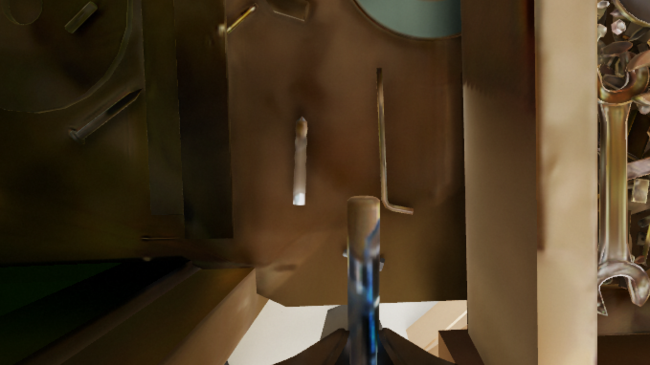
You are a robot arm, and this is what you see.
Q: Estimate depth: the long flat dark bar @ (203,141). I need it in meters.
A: 0.267
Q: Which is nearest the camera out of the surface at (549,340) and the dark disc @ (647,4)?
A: surface at (549,340)
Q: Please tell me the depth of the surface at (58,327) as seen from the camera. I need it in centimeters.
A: 17.4
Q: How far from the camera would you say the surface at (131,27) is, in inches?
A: 10.6
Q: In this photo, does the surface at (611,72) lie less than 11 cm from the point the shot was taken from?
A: No.
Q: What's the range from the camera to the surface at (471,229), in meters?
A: 0.233
